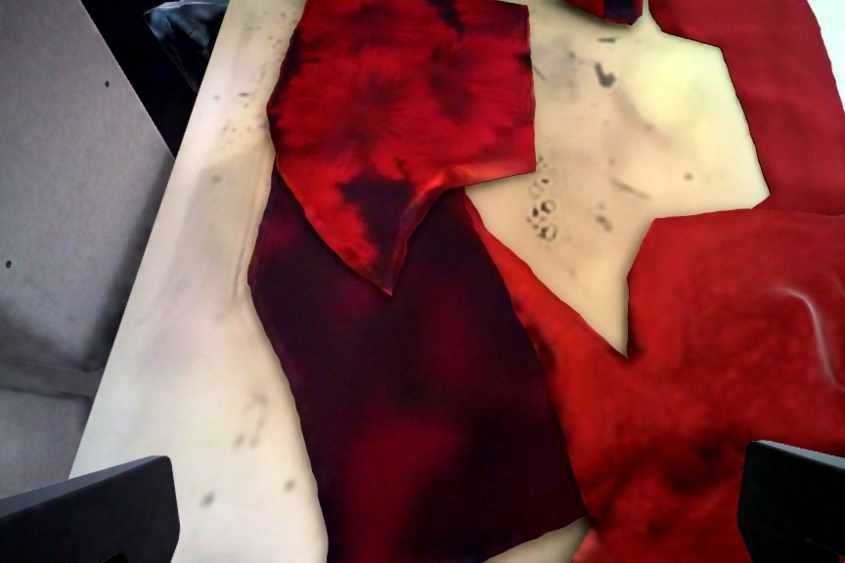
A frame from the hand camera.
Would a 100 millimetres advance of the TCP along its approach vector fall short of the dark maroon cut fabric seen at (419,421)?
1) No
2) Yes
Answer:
2) Yes
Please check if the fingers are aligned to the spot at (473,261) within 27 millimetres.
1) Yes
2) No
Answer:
2) No
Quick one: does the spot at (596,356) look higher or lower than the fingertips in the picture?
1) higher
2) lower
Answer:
1) higher
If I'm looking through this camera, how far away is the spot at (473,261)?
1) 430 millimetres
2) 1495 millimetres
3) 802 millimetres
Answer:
1) 430 millimetres
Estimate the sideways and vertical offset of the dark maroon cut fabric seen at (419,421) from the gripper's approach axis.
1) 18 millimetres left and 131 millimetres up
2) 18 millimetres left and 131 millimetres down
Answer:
2) 18 millimetres left and 131 millimetres down
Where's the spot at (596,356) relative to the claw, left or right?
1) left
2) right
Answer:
2) right
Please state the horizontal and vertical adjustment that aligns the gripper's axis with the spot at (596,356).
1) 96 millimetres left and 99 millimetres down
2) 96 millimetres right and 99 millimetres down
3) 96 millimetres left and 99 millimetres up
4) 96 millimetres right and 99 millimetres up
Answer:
2) 96 millimetres right and 99 millimetres down
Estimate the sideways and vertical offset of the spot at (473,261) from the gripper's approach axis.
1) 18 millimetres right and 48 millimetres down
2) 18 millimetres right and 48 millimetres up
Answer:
1) 18 millimetres right and 48 millimetres down
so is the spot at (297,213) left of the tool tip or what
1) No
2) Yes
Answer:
2) Yes
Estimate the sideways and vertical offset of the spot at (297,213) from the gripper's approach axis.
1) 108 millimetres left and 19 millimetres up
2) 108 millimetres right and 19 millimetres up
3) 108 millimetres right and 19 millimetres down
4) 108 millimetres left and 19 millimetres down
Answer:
4) 108 millimetres left and 19 millimetres down
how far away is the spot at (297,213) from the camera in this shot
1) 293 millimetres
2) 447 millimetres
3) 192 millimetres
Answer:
2) 447 millimetres
